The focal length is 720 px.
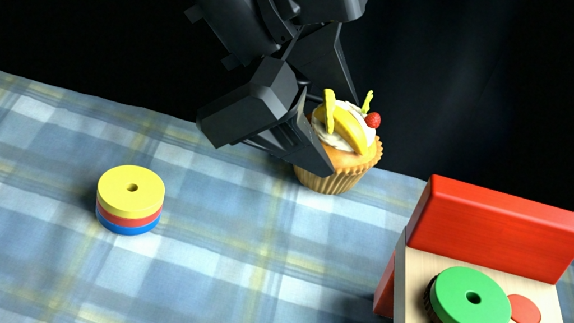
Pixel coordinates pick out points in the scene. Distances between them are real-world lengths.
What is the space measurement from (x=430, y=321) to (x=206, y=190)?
0.654ft

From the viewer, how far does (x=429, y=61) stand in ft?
2.82

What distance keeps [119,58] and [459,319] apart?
4.477ft

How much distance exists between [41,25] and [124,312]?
4.614ft

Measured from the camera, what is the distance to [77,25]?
5.272 feet

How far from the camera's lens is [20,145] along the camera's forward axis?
510 millimetres

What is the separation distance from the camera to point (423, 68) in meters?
0.86

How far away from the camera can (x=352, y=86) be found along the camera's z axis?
0.57 meters

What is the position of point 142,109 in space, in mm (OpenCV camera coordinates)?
(-115, -42, 571)

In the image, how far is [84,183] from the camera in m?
0.49

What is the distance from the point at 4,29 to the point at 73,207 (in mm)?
1479

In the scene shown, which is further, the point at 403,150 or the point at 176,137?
the point at 403,150

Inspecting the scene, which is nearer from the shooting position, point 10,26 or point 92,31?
point 92,31

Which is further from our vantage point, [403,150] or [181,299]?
[403,150]

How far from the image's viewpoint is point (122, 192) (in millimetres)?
465

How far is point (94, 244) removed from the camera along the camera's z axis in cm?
45.9

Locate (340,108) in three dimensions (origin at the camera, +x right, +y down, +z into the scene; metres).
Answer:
(0.038, -0.037, 0.507)

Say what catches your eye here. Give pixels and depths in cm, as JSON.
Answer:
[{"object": "stacked rings", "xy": [139, 202], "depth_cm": 46.1}]
